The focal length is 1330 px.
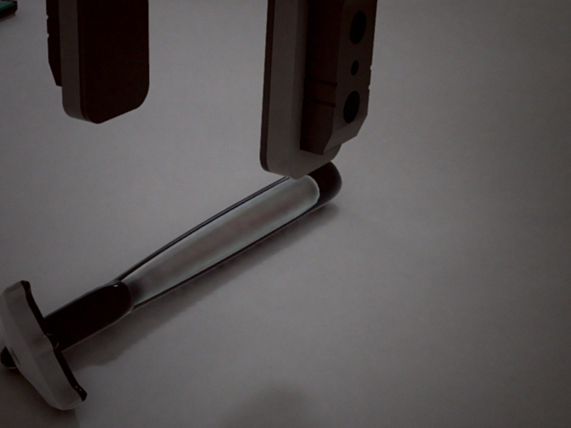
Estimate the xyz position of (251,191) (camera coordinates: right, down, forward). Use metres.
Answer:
(-0.009, -0.006, 0.343)

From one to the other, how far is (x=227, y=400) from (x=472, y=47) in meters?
0.25

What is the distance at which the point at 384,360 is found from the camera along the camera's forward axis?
266mm

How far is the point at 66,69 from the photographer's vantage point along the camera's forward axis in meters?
0.28

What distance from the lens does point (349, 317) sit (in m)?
0.28

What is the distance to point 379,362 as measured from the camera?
0.27 metres

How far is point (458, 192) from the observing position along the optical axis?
348mm

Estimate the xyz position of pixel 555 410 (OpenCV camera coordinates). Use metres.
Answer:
(0.051, 0.037, 0.252)

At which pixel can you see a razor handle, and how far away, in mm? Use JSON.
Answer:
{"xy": [258, 219], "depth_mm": 307}

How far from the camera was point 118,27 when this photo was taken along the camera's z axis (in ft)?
0.93

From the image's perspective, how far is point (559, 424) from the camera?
0.25 metres

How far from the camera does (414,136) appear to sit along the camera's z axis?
38.6cm

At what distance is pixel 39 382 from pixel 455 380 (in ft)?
0.26

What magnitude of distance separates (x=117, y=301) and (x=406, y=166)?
0.401 feet

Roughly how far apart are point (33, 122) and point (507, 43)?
0.598ft

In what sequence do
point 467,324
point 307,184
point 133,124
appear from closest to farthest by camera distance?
point 467,324 → point 307,184 → point 133,124

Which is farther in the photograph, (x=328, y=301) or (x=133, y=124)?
(x=133, y=124)

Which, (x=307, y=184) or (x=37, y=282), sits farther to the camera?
(x=307, y=184)
